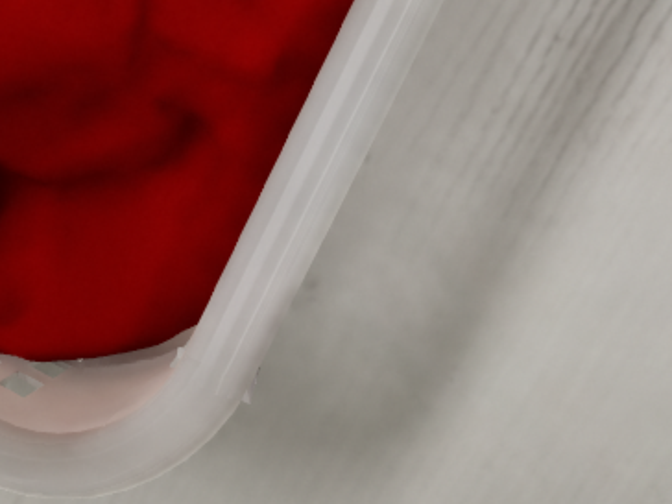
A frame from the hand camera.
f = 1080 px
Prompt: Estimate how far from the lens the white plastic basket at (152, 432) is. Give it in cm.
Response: 18.9

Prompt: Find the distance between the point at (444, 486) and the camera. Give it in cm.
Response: 29.4

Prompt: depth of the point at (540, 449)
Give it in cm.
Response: 29.0

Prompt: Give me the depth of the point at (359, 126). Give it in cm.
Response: 18.6

